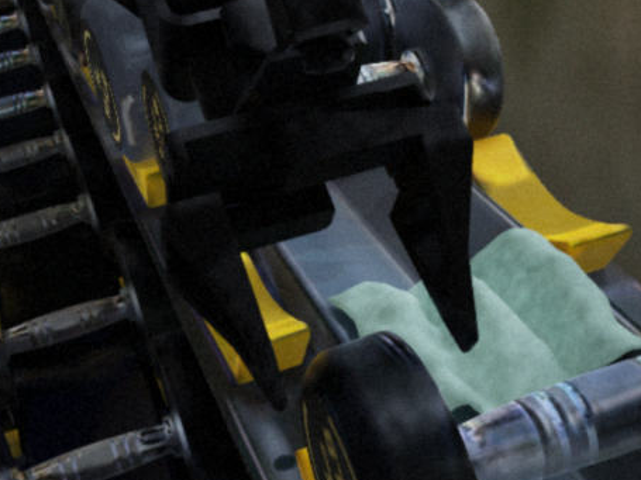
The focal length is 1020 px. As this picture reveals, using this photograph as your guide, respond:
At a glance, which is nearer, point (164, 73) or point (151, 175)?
point (164, 73)

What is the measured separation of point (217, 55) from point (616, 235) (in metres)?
0.280

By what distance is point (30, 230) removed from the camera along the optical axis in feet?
4.127

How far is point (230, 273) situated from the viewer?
1.165 ft

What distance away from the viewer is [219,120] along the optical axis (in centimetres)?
37.0

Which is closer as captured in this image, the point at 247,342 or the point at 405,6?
the point at 247,342

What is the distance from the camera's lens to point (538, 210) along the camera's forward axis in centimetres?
64.4

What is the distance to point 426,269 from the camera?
405mm

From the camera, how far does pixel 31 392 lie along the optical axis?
3.670ft

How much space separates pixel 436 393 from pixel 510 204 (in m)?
0.332

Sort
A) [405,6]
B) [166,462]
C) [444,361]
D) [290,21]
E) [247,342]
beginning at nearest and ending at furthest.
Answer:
1. [290,21]
2. [247,342]
3. [444,361]
4. [405,6]
5. [166,462]

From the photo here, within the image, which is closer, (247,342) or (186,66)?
(247,342)

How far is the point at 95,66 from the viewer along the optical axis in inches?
29.26

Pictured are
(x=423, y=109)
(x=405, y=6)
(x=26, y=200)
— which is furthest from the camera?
(x=26, y=200)

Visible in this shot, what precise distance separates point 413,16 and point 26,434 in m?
0.625

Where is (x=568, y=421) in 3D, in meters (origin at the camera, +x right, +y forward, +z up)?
(0.091, 0.377, -0.067)

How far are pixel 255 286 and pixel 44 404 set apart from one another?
0.580 metres

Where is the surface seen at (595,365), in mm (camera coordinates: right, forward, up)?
(125, 469, -57)

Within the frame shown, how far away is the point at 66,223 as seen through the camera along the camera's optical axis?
1.274 m

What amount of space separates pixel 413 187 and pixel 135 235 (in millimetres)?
694

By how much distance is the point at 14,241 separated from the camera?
1.258m

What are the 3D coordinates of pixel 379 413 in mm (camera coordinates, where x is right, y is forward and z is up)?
(19, 333, -56)

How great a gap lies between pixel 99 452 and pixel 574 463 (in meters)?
0.590
